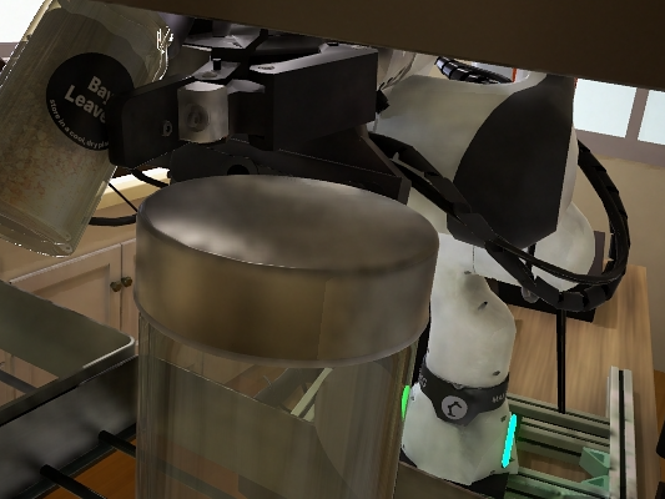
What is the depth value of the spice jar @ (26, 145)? 20.9 cm.
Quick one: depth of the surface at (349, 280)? 9.3 cm.
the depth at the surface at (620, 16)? 5.6 cm.
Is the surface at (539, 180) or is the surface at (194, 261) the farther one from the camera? The surface at (539, 180).
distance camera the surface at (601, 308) 172.7 cm.
